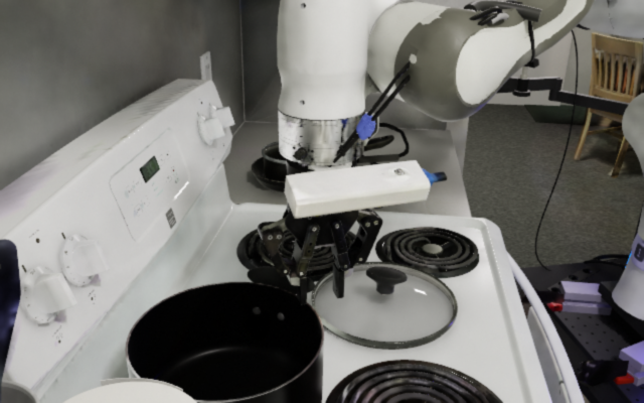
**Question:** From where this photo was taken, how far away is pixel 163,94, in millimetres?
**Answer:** Around 1049 mm.

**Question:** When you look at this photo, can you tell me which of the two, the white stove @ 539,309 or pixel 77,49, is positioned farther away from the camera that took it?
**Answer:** The more distant is the white stove @ 539,309.

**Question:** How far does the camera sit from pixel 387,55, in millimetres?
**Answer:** It's 567 mm away.

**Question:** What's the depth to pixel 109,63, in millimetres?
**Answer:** Estimated at 933 mm.

